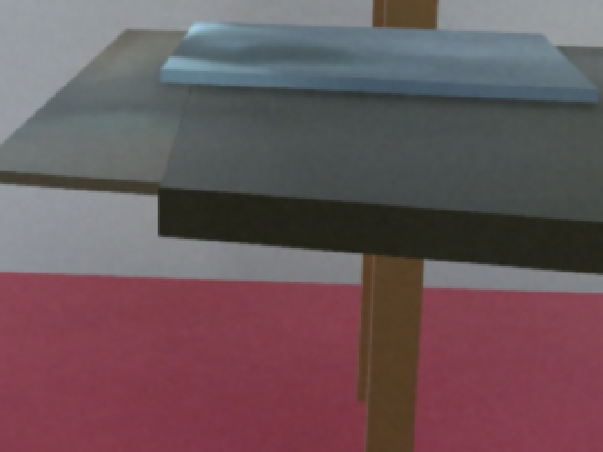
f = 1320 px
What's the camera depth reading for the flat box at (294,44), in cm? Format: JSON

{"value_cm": 81.2}

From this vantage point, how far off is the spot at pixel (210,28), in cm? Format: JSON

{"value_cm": 87.8}

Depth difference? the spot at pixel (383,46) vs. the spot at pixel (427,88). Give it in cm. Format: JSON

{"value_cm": 12.7}

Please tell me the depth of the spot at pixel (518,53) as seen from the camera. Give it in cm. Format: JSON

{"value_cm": 80.3}

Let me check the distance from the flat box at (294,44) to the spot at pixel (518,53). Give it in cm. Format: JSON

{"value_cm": 13.7}

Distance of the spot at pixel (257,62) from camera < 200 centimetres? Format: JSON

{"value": true}

